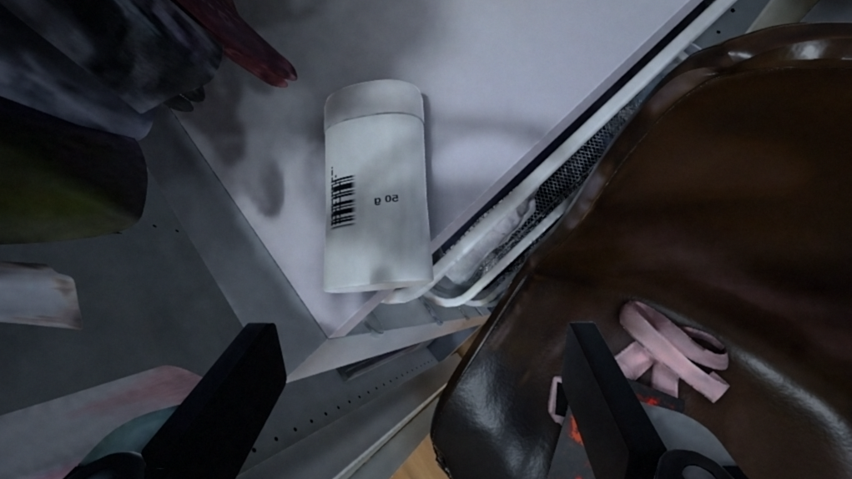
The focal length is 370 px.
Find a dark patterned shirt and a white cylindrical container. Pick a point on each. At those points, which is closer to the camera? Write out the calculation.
Dark patterned shirt: pixel (128, 44), depth ≈ 10.4 cm
White cylindrical container: pixel (386, 164), depth ≈ 19.0 cm
Compare the depths: 10.4 < 19.0
Answer: dark patterned shirt
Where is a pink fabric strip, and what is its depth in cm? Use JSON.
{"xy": [652, 338], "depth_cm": 53.5}
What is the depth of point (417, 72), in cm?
23.7
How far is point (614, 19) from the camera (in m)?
0.216
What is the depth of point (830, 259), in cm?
34.3
